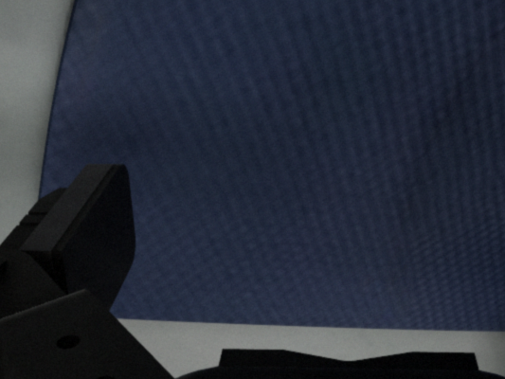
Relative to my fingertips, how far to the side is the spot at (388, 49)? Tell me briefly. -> 0.6 in to the right, roughly.
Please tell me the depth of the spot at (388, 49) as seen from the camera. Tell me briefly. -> Somewhere near 10.0 in.
